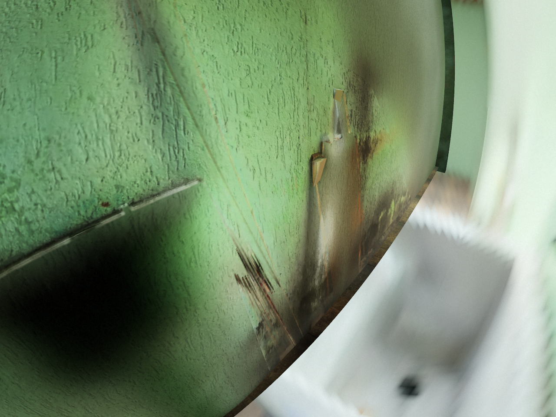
measured depth of the spot at pixel column 338, row 101 (inches) = 25.2
range to the spot at pixel column 318, row 168 (inches) = 24.5
distance from camera to the spot at pixel column 313, row 173 (inches) = 25.1
the spot at pixel column 340, row 91 depth value (inches) = 24.3
the spot at pixel column 316, row 178 distance from viewpoint (inches) = 25.6
the spot at pixel column 317, row 172 camera depth (inches) = 24.8
